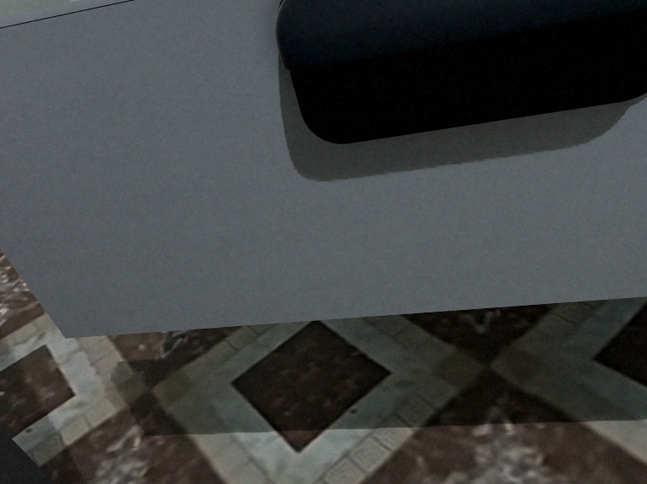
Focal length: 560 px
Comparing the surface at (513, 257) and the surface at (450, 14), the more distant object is the surface at (513, 257).
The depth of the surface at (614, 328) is 42 cm.
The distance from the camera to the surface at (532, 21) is 14 cm.
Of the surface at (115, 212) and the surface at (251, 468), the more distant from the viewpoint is the surface at (251, 468).
